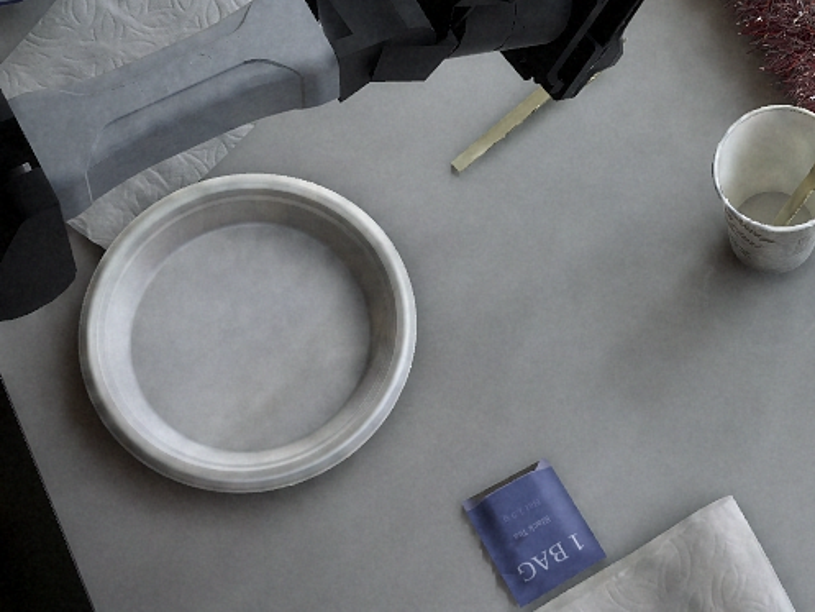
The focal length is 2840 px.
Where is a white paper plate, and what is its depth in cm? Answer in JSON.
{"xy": [289, 351], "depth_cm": 189.9}
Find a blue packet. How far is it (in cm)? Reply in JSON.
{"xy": [522, 522], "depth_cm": 184.7}
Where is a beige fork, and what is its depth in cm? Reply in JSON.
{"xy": [492, 135], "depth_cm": 195.9}
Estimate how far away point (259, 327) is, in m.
1.906
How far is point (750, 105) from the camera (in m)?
1.976
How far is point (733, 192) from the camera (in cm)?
191.1
